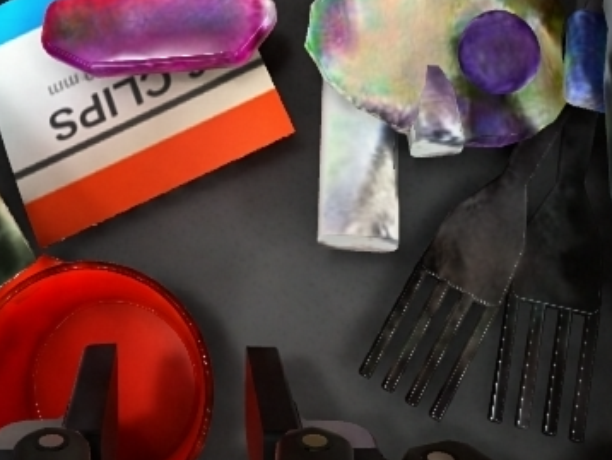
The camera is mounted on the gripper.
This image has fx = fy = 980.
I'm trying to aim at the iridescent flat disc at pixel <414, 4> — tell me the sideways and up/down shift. right by 58 millimetres and up by 74 millimetres
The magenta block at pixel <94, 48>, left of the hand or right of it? left
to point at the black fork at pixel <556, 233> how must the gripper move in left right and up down right by 95 millimetres and up by 17 millimetres
